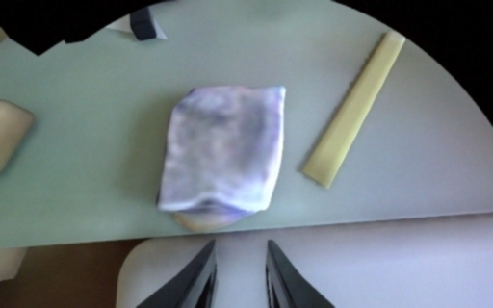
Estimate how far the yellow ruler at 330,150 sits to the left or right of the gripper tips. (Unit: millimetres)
85 mm right

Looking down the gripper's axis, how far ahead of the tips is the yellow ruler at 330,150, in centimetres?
6.5 cm

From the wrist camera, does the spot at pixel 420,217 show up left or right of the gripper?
right

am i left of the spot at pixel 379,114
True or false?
true

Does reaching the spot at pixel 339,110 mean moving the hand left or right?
right

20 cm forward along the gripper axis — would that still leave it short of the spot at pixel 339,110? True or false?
false

